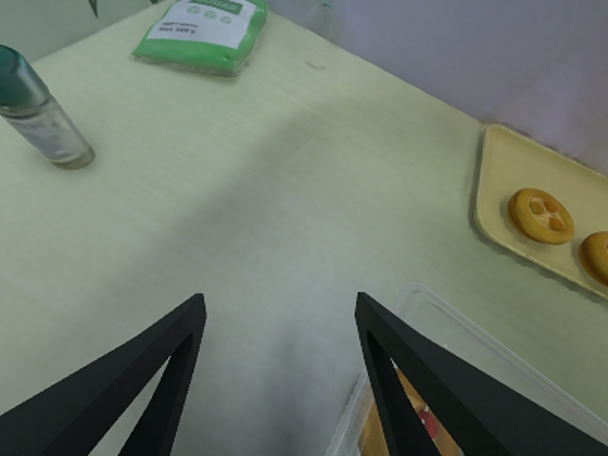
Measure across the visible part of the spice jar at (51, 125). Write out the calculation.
Actual span: about 3.9 cm
Endpoints: (32, 145), (65, 112)
Apparent span = sqrt((65 - 32)^2 + (145 - 112)^2) = 47 px
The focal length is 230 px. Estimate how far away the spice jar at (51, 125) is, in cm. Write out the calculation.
Distance from the camera = focal length * actual span / apparent span = 230 * 3.9 / 47 = 19.1 cm
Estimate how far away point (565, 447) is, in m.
0.04
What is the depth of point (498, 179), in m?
0.32
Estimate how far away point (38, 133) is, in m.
0.18
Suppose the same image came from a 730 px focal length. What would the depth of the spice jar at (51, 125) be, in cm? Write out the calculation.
Distance from the camera = focal length * actual span / apparent span = 730 * 3.9 / 47 = 60.6 cm
